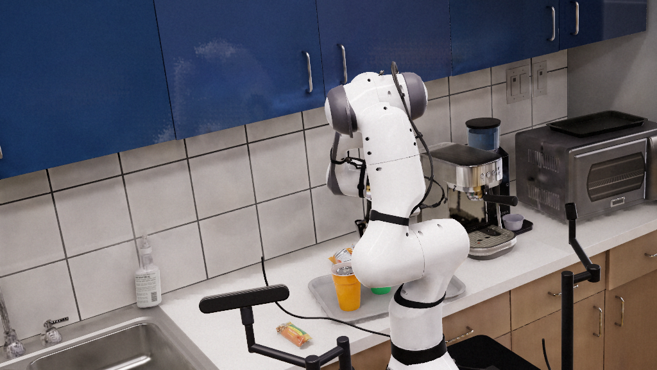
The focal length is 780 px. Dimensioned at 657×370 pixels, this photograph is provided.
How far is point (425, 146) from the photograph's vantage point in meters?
1.583

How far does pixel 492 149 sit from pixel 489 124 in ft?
0.288

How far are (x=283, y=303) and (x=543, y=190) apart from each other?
1.010 meters

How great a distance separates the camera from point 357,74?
7.065 ft

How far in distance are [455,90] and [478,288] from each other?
869 millimetres

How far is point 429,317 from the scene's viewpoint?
1590 millimetres

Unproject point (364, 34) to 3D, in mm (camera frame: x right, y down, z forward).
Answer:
(99, -412, 2136)

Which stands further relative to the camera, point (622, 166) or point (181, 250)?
point (622, 166)

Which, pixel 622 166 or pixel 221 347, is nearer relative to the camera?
pixel 221 347

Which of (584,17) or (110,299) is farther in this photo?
(584,17)

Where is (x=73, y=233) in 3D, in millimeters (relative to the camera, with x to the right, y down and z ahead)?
(-727, 138, 2222)

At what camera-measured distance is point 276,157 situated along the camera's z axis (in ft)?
8.235

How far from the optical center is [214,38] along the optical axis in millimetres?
1914

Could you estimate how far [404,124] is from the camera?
60.89 inches

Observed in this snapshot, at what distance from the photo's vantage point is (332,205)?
2.665 metres

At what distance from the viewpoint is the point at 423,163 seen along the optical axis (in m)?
2.529

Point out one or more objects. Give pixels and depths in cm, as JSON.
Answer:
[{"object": "black tray", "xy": [584, 123], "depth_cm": 278.1}, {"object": "soap pump bottle", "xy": [145, 273], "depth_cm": 229.3}, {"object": "drip tray", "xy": [475, 251], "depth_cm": 240.0}]

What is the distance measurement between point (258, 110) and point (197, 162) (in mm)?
432
